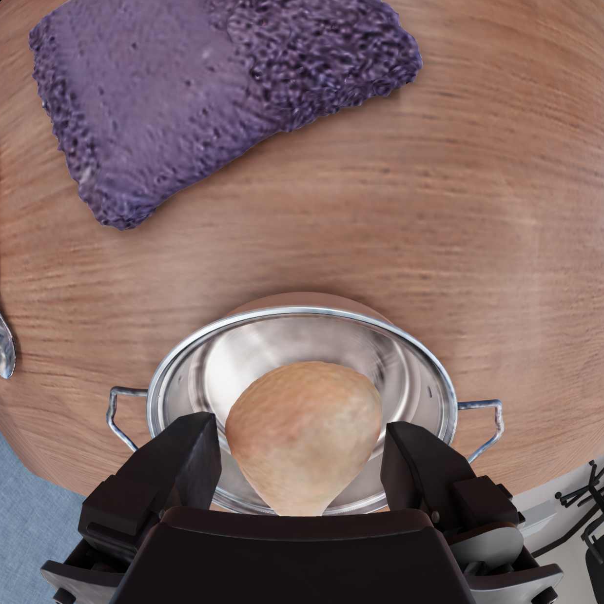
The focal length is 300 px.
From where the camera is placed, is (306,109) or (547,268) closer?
(306,109)

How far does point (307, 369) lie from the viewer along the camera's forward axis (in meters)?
0.084

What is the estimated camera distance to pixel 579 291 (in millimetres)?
94

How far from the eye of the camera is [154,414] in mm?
80

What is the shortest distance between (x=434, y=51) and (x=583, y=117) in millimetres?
76

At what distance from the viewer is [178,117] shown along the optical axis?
0.062 meters

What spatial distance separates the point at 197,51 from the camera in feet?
0.179

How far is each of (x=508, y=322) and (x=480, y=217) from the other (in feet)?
0.151

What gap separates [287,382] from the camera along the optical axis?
0.080 meters

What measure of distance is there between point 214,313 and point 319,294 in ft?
0.124

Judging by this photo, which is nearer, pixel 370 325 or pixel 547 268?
pixel 370 325

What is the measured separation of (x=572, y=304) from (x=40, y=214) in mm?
237

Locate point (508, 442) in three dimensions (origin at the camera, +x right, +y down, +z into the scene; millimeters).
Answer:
(118, 81, 127)

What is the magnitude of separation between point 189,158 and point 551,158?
0.126m

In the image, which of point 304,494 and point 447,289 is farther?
point 447,289

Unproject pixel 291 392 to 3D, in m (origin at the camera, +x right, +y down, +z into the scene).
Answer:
(-0.003, 0.024, 0.078)

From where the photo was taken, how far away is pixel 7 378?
106 millimetres

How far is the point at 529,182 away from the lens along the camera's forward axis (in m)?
0.079

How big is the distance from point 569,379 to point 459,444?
0.075m

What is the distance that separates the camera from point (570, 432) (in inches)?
5.09

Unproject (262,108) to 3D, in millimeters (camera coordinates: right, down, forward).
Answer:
(-10, -47, 62)
